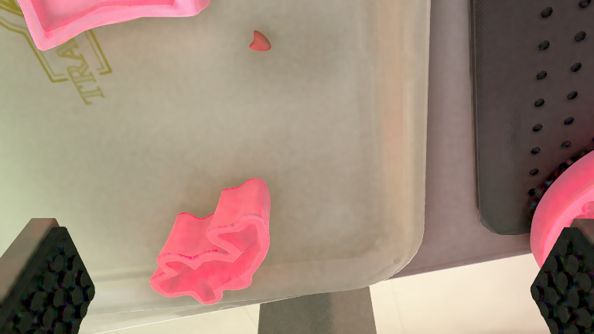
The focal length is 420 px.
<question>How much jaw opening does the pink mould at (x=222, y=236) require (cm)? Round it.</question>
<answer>approx. 5 centimeters</answer>
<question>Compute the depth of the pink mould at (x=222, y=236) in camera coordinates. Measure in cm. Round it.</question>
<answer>approx. 19 centimeters</answer>
